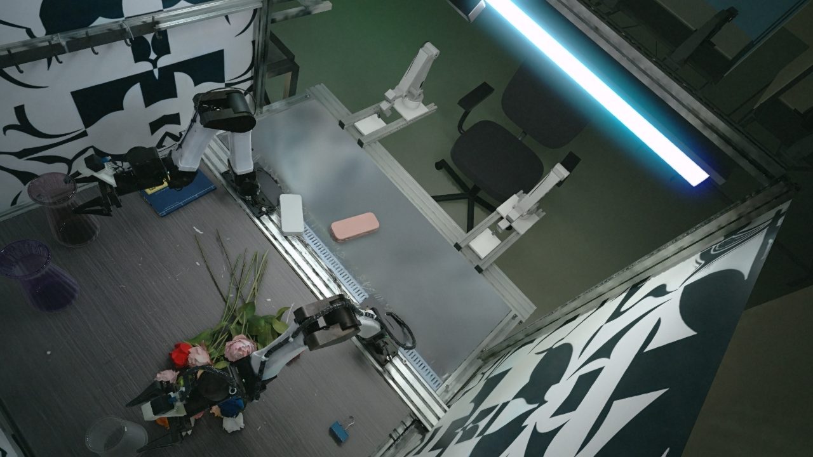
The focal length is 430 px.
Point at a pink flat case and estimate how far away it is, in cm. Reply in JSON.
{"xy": [351, 225], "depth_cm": 145.7}
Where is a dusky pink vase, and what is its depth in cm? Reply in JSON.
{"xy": [47, 186], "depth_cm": 105.1}
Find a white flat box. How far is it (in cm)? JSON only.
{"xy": [292, 217], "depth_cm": 140.5}
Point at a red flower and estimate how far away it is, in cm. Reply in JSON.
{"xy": [182, 355], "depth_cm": 107.9}
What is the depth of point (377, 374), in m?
1.26
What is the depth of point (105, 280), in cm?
115.6
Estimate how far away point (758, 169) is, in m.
0.64
